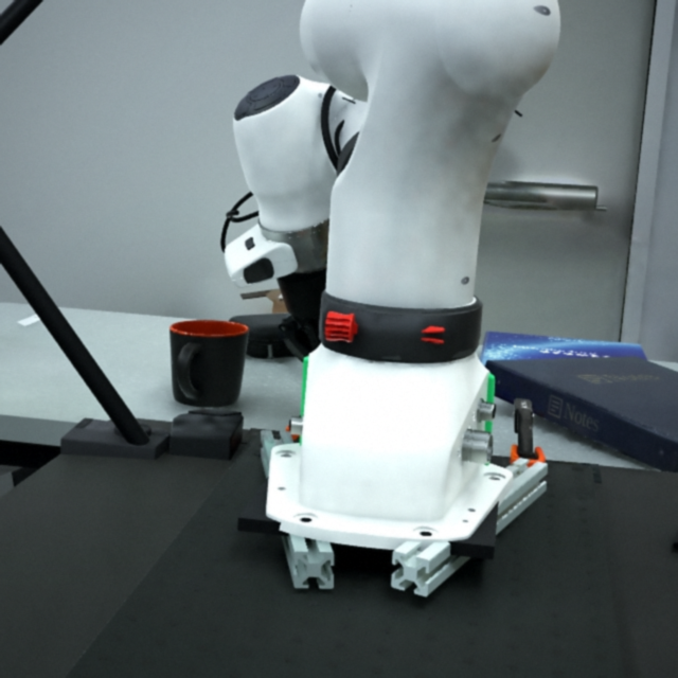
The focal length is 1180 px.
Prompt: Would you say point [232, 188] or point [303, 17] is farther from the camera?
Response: point [232, 188]

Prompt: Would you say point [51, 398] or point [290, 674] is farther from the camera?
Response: point [51, 398]

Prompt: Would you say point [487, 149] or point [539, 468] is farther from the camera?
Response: point [539, 468]

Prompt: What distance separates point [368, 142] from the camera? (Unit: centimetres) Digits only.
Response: 80.0

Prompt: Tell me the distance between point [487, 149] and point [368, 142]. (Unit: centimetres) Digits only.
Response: 8.2

